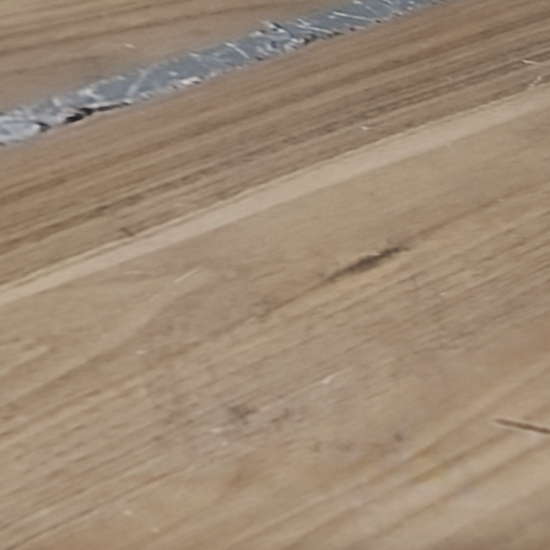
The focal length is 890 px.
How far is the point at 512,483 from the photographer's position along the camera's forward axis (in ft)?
0.801

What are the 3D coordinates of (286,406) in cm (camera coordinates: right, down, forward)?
(0.3, 3.7, 25.3)

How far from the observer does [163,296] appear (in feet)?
0.907

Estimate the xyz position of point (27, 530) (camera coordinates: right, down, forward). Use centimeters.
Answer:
(-6.2, 6.5, 21.6)

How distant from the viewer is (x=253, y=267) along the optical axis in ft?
0.950

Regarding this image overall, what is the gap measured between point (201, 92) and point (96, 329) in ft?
0.416

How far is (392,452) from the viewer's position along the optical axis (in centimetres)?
24.6

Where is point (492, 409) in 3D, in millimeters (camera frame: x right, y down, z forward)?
(60, 38, 261)

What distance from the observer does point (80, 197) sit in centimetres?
30.4

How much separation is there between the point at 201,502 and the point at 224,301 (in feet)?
0.233

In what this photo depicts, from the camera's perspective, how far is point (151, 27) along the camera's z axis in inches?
15.04

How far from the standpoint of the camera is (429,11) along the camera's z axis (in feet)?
1.341

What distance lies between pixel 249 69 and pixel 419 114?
0.226 feet

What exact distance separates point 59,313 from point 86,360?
2.0cm

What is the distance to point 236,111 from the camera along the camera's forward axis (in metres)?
0.347

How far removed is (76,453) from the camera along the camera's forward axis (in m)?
0.234
